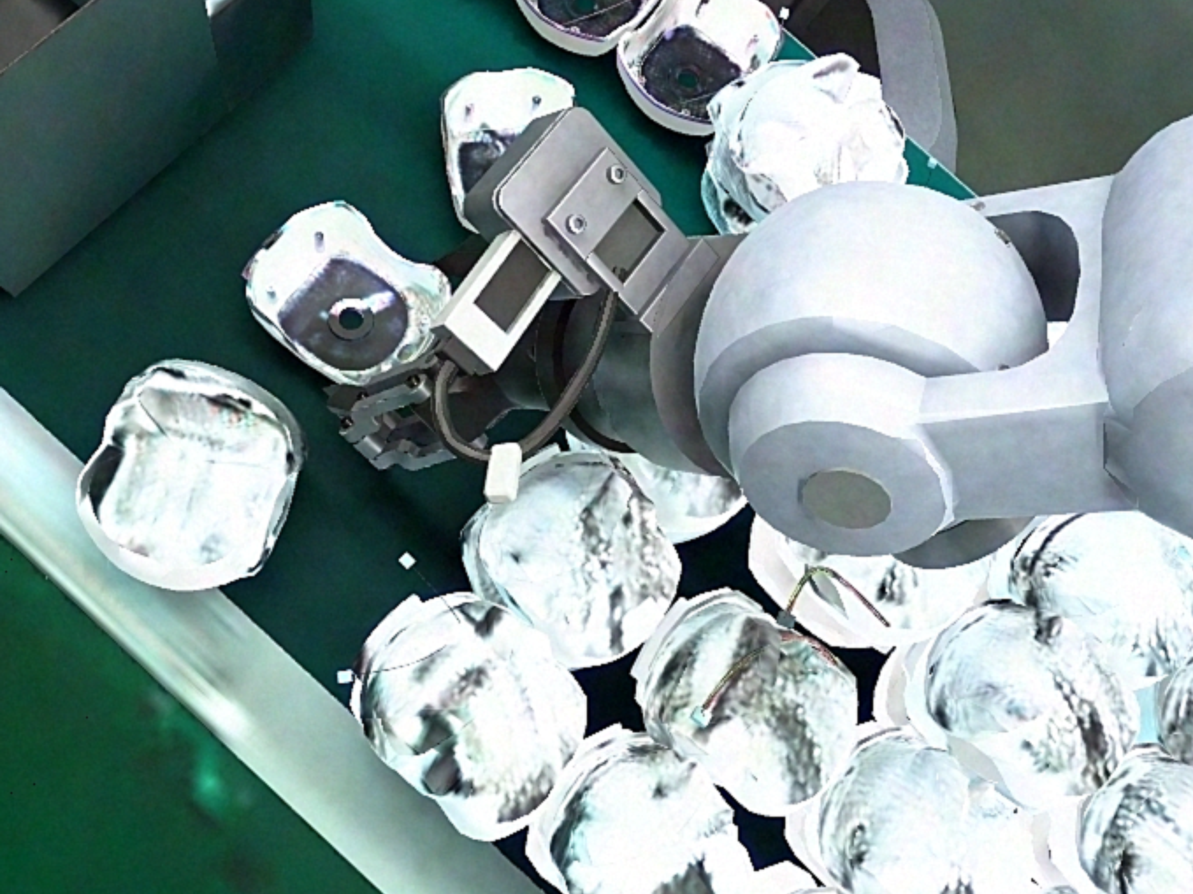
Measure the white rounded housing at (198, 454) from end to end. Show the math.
Real span ≈ 9.0 cm
Opposite edges: (141, 581), (236, 374)
Span in pixels = √((236 - 141)² + (581 - 374)²) = 228 px
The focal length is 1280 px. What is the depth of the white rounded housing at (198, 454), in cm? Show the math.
Depth = focal length · real span / span in pixels = 1280 · 9.0 / 228 = 50.5 cm
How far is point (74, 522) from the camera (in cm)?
55.0
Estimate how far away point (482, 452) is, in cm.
33.1
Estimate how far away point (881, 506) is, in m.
0.315
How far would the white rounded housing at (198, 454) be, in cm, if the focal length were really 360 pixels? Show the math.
Depth = focal length · real span / span in pixels = 360 · 9.0 / 228 = 14.2 cm
